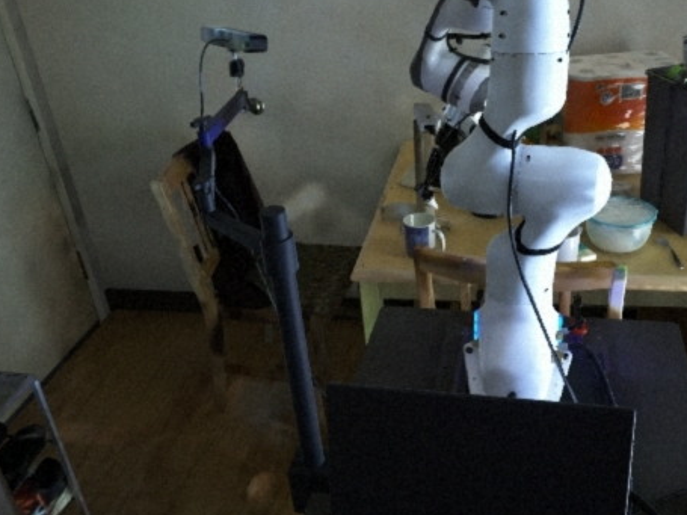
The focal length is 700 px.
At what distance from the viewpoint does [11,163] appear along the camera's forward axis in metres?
2.470

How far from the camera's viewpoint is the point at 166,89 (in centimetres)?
253.7

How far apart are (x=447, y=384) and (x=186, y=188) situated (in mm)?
1231

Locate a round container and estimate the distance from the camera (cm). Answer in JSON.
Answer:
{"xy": [600, 239], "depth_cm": 159.8}

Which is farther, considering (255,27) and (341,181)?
(341,181)

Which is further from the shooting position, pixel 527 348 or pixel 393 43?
pixel 393 43

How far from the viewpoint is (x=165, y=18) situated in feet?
7.897

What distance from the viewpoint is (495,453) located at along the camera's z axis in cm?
74.7

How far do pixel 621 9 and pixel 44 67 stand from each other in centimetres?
200.1

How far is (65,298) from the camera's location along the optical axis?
2776mm

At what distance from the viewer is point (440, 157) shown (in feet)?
5.074

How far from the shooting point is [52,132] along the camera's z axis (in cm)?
269.7

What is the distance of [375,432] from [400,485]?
7.0 cm

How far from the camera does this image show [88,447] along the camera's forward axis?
234.5 centimetres

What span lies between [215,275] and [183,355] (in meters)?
0.636

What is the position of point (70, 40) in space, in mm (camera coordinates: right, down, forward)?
(-973, -774, 2526)

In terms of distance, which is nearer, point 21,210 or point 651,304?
point 651,304

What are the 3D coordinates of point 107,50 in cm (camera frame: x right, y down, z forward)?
(-83.6, -73.4, 251.3)
